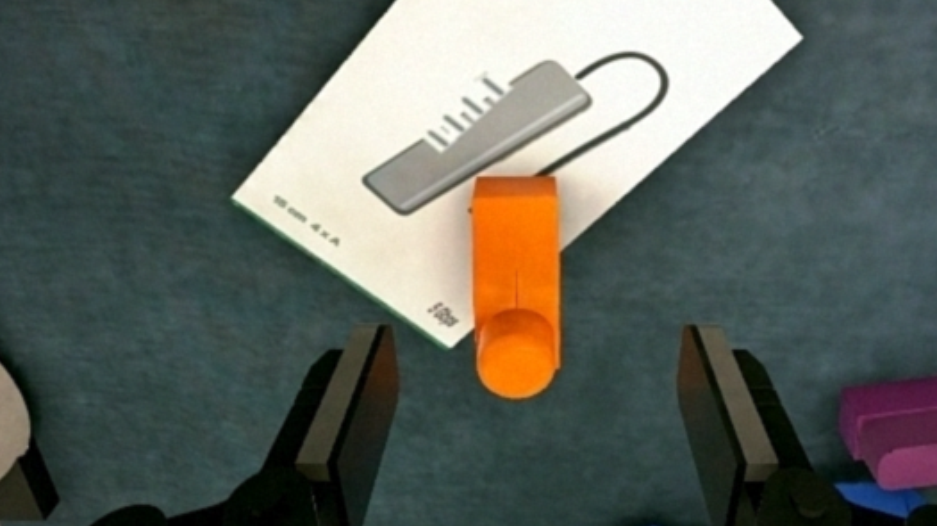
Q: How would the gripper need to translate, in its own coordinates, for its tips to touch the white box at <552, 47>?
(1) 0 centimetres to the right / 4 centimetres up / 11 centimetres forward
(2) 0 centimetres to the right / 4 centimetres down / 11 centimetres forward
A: 1
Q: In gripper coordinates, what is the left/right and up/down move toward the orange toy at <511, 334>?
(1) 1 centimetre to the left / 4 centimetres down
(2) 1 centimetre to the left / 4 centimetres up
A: 1
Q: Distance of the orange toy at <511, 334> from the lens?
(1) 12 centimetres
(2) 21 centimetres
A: 2
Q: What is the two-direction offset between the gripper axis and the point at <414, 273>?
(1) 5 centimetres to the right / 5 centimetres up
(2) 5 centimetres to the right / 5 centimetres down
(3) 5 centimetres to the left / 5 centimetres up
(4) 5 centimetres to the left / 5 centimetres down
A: 4
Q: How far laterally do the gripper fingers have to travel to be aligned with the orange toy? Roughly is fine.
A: 1 centimetre to the left
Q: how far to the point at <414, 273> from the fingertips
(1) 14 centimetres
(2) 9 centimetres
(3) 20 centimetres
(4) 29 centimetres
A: 1
